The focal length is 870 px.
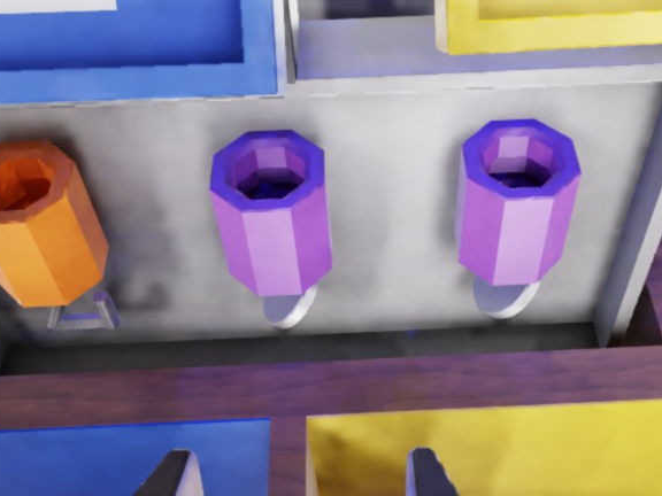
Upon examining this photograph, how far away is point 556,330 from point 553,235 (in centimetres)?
5.0

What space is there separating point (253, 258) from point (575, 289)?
0.071 meters

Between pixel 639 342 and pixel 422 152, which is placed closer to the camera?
pixel 422 152

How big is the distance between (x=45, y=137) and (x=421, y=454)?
7.7 centimetres

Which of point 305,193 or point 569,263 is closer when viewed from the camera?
point 305,193

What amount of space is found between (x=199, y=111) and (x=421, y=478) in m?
0.066

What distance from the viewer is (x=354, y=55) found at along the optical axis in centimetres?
11.8

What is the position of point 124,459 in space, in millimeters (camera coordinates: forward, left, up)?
(156, 37, -38)

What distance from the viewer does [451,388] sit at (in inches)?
5.82

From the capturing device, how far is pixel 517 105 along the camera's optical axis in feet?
0.436

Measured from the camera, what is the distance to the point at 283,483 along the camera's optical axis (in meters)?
0.139

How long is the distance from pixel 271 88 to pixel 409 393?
0.295 ft

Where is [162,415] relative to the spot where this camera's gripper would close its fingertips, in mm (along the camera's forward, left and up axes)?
(41, 25, 3)

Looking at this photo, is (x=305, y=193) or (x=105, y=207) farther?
(x=105, y=207)

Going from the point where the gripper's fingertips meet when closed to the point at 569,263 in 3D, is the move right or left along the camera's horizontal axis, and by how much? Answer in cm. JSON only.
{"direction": "right", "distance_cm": 4.8}

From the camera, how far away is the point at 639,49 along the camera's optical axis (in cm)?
11.6

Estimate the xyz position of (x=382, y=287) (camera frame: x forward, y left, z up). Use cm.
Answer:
(16.9, -1.0, -0.8)

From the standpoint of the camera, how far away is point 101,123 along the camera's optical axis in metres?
0.135

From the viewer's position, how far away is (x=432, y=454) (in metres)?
0.101

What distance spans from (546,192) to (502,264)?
0.053ft

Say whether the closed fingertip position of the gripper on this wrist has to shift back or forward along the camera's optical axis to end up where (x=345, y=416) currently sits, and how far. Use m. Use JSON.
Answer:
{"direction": "forward", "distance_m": 0.039}

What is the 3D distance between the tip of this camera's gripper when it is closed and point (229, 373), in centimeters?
4.8

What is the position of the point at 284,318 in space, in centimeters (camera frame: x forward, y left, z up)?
(14.9, 0.8, -1.2)

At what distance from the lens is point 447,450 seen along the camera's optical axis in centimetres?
15.6

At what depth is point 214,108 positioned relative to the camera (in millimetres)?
133
